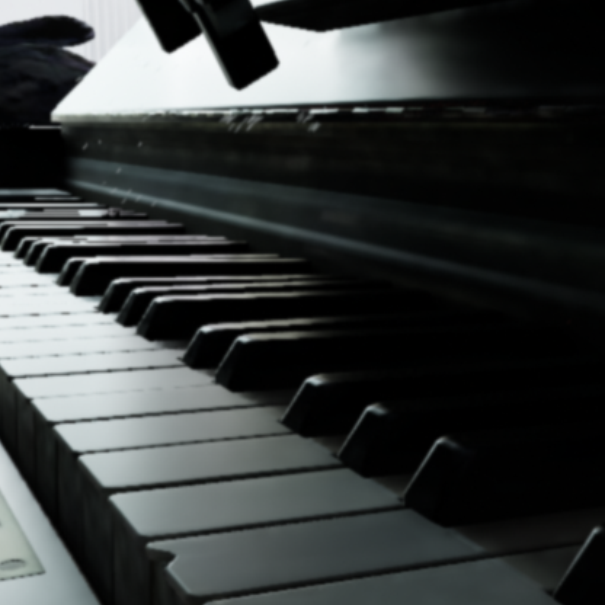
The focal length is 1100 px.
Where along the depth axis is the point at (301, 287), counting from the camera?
approximately 38.3 cm
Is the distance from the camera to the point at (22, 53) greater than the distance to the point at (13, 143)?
yes
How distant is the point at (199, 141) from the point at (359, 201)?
approximately 18.7 cm
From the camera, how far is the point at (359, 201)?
approximately 43.5 cm
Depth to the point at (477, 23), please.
approximately 38.2 cm
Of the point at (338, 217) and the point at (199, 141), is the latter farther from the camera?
yes
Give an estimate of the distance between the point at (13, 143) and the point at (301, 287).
approximately 58.2 cm
